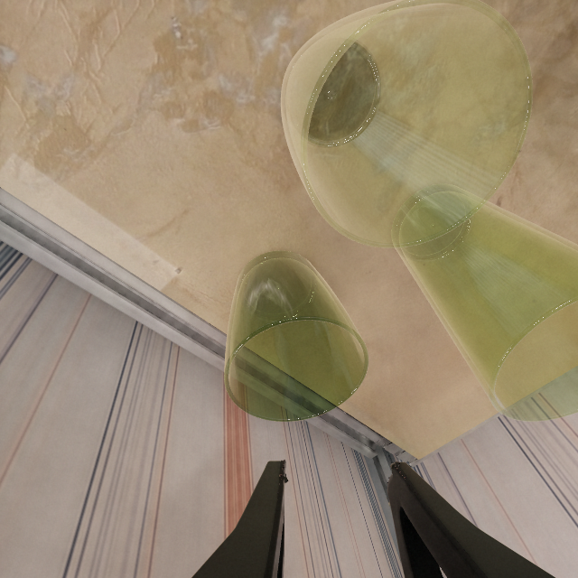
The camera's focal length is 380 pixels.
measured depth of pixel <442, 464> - 477mm
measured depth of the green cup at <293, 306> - 198mm
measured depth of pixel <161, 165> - 227mm
